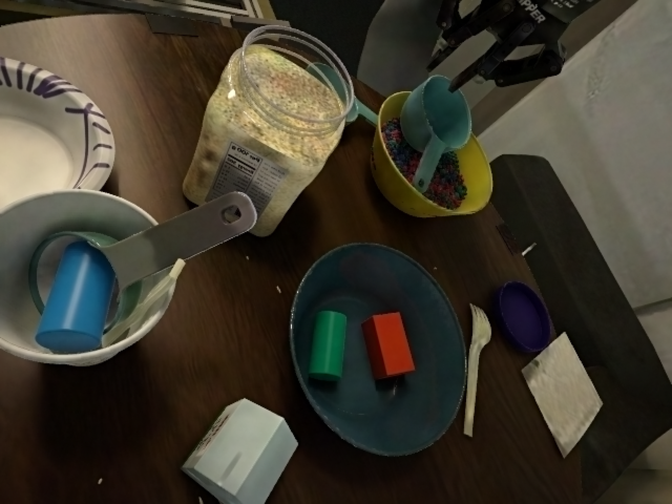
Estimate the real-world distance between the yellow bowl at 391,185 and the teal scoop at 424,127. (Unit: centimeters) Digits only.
7.6
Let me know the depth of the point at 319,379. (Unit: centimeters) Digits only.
34.6
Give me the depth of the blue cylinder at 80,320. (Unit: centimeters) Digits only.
19.6
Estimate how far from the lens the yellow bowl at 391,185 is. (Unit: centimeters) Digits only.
44.8
